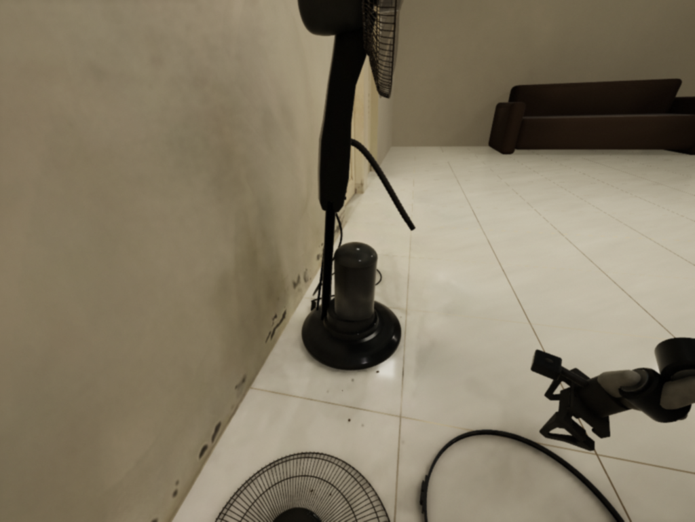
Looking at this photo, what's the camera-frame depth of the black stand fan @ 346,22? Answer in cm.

Its depth is about 47.8 centimetres.

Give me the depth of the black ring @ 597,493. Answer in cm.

It's roughly 49.9 centimetres from the lens.

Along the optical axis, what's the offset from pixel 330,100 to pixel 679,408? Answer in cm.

Approximately -18.1 centimetres.

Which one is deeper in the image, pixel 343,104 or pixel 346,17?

Pixel 343,104 is the more distant one.

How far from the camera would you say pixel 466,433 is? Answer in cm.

Around 58.7 centimetres.

